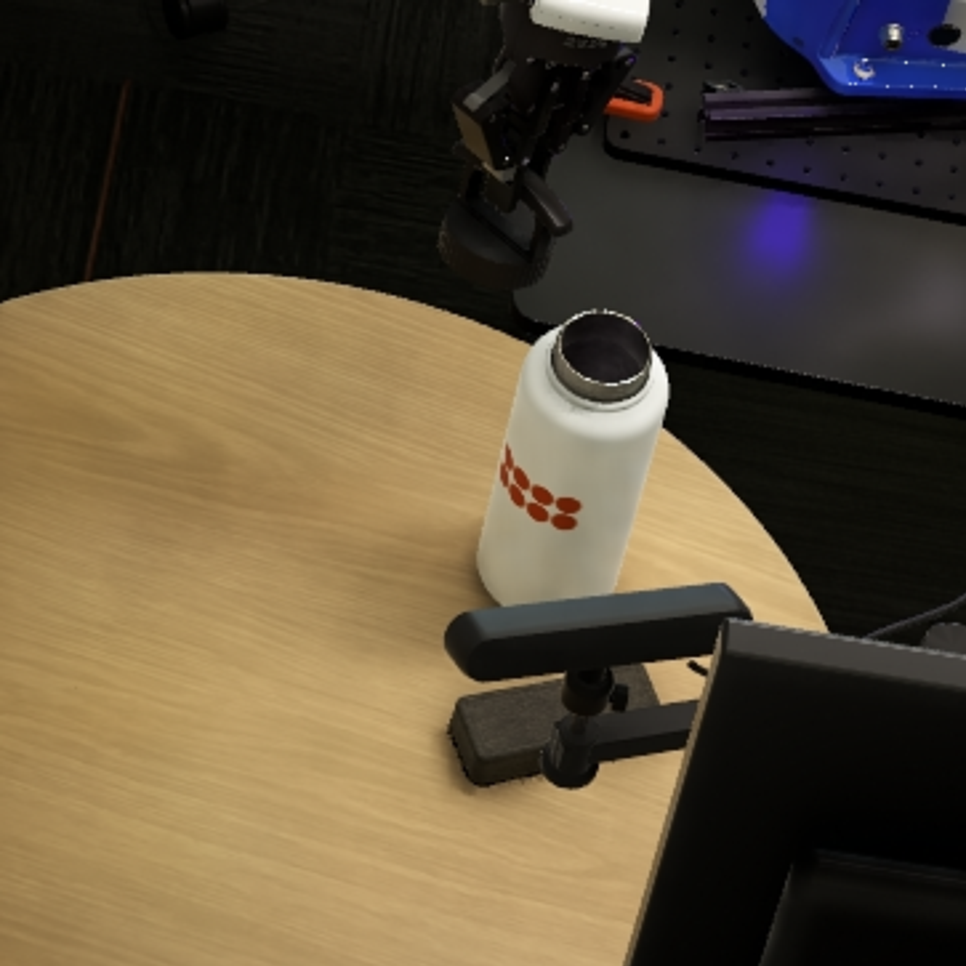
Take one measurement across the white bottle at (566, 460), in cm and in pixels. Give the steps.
Physical span ≈ 9.0 cm
Edge pixels: (503, 445), (646, 480)
Span in the image = sqrt((646 - 503)^2 + (480 - 445)^2) = 147 px
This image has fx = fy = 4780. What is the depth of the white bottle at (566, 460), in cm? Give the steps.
Depth = focal length * physical span / span in the image = 4780 * 9.0 / 147 = 292.7 cm
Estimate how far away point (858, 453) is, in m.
4.04
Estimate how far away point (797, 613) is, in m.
3.06
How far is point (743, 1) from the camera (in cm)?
333.8
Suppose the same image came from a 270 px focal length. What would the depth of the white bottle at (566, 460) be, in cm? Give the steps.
Depth = focal length * physical span / span in the image = 270 * 9.0 / 147 = 16.5 cm
